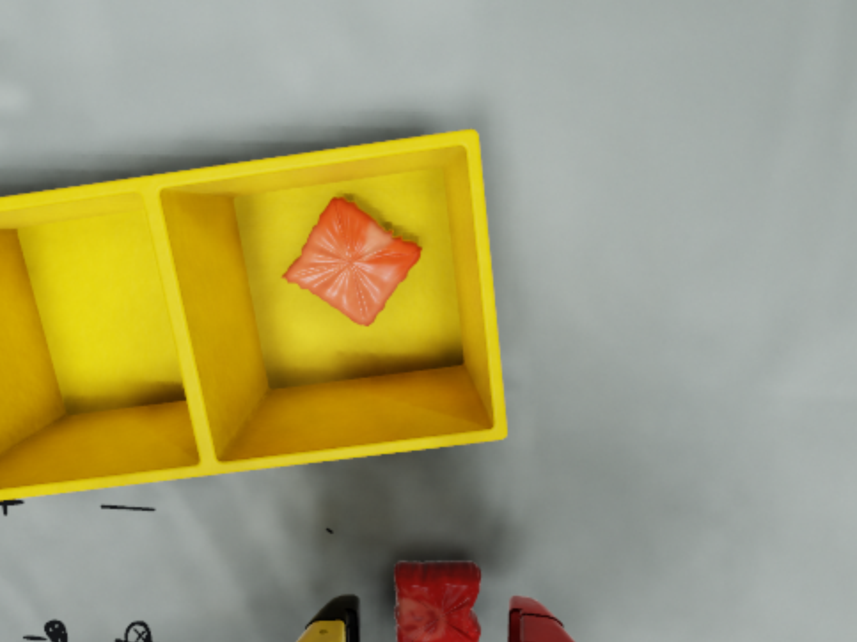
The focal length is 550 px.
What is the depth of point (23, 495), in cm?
9.2
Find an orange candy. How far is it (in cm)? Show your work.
Position in the image: (359, 279)
Opposite edges: (309, 234), (394, 290)
Apparent size = √((394 − 309)² + (290 − 234)²) = 102 px
True size ≈ 2.1 cm
Depth = focal length × true size ÷ apparent size = 550 × 2.1 ÷ 102 = 11.3 cm
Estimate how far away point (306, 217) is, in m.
0.12
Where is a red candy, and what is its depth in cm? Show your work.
Position in the image: (428, 586)
Opposite edges: (396, 605), (473, 605)
Apparent size = 473 − 396 = 77 px
True size ≈ 1.9 cm
Depth = focal length × true size ÷ apparent size = 550 × 1.9 ÷ 77 = 13.6 cm
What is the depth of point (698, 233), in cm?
12.1
